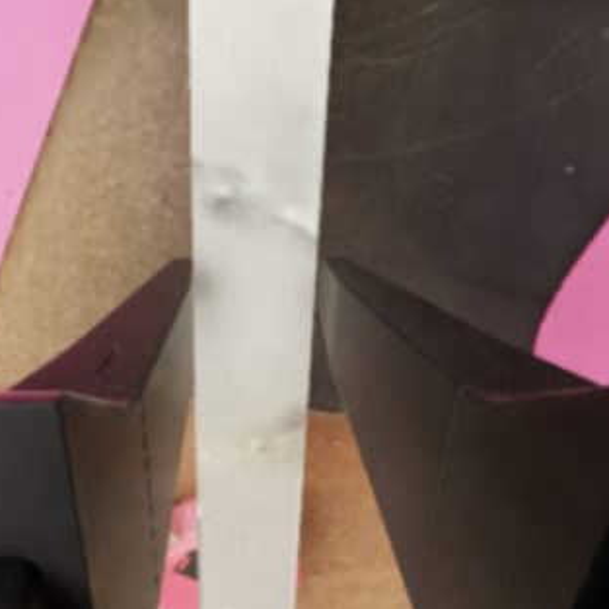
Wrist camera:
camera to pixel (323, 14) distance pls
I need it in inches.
3.6 inches

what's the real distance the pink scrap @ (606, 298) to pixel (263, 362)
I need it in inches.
4.9 inches

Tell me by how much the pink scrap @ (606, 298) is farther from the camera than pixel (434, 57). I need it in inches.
1.9 inches

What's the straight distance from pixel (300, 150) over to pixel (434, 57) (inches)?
2.6 inches

